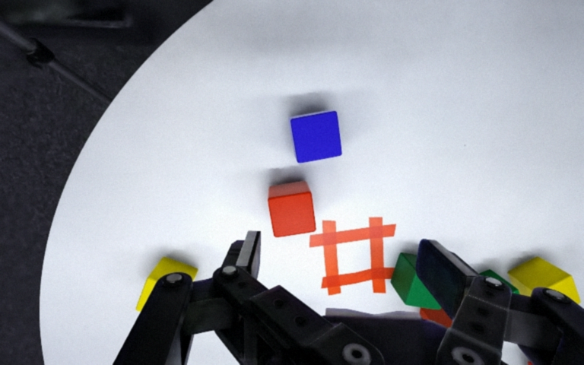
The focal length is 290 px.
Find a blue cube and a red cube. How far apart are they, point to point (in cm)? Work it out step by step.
Blue cube: at (319, 138), depth ≈ 30.7 cm
Red cube: at (296, 206), depth ≈ 32.4 cm
Difference in the image plane ≈ 7.7 cm
Depth difference = 32.4 − 30.7 = 1.7 cm
Distance = √(difference in the image plane² + depth difference²) = √(7.7² + 1.7²) = 7.9 cm
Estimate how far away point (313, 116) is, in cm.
30.1
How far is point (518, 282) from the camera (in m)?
0.405
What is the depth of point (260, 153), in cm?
35.7
